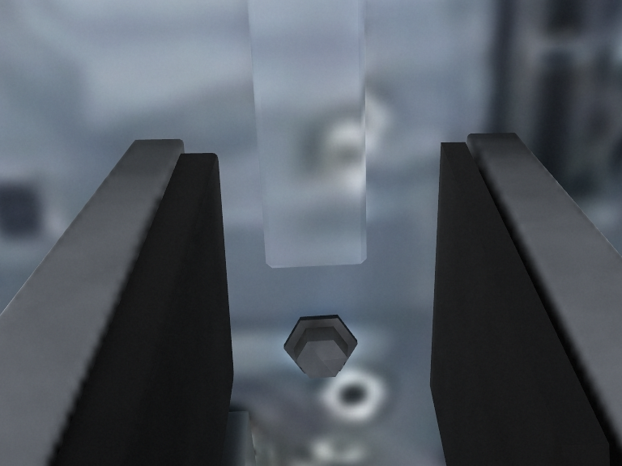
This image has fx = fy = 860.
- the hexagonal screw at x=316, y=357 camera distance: 86 mm
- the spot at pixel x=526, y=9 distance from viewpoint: 74 mm
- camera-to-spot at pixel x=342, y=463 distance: 97 mm
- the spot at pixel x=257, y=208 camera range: 82 mm
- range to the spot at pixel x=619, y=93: 78 mm
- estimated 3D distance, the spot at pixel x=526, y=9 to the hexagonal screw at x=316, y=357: 39 mm
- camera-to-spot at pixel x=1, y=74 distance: 75 mm
